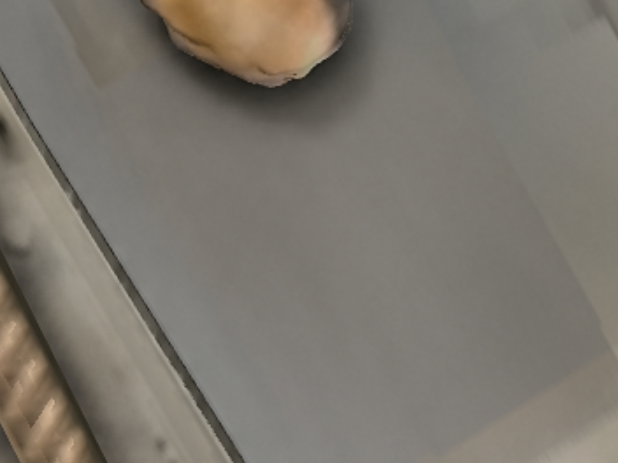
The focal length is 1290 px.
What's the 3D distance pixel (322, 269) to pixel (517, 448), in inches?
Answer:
About 2.1 inches, straight-line.
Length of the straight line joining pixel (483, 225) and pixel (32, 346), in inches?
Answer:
Estimated: 3.5 inches.
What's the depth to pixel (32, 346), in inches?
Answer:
Pixel (32, 346) sits about 9.4 inches away.
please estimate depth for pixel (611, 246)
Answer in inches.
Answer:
Roughly 10.3 inches.
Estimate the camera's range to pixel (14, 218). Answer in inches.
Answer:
About 9.8 inches.
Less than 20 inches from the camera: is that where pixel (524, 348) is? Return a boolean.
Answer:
true
